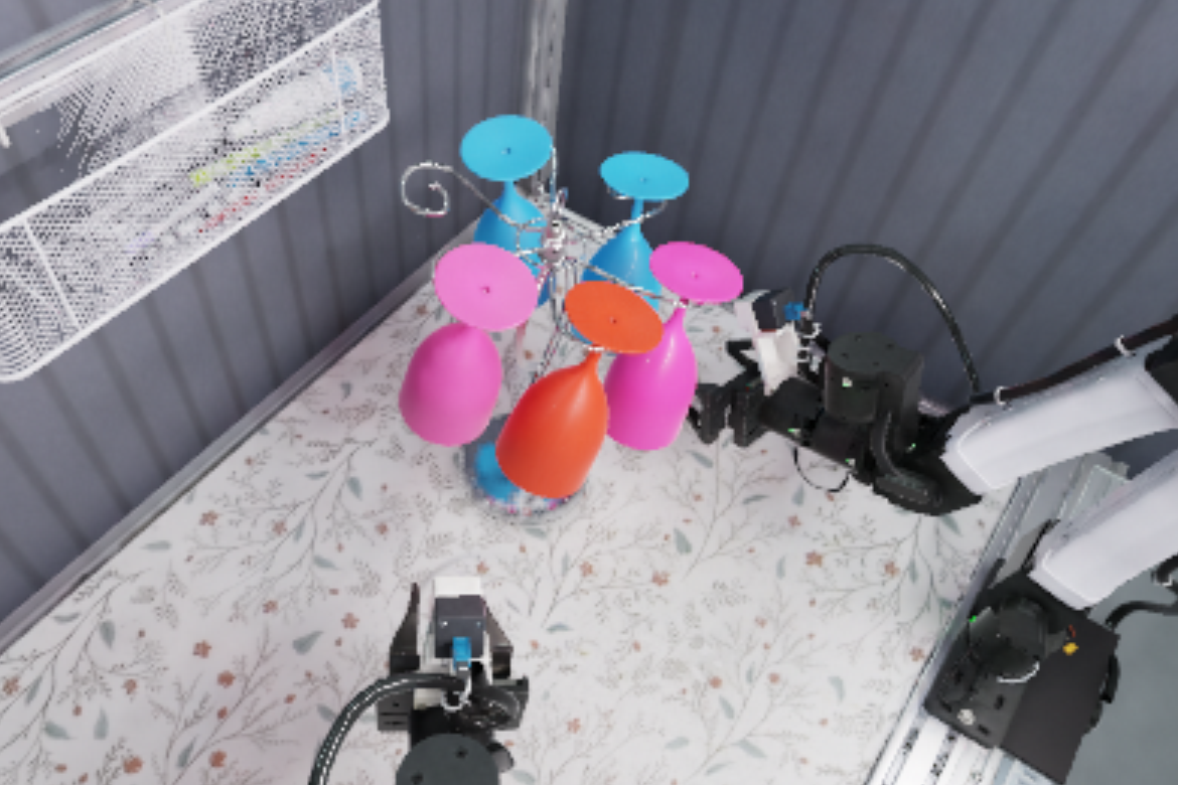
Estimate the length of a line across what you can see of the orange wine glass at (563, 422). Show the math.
Physical size ≈ 7.4 cm
Opposite edges: (520, 401), (603, 442)
Size in pixels = √((603 - 520)² + (442 - 401)²) = 93 px
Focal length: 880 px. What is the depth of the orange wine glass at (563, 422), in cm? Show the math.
Depth = focal length · physical size / size in pixels = 880 · 7.4 / 93 = 70.0 cm
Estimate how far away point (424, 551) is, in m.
0.910
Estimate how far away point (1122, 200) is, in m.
0.814
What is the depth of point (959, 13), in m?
0.796
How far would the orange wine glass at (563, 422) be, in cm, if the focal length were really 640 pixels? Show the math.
Depth = focal length · physical size / size in pixels = 640 · 7.4 / 93 = 50.9 cm
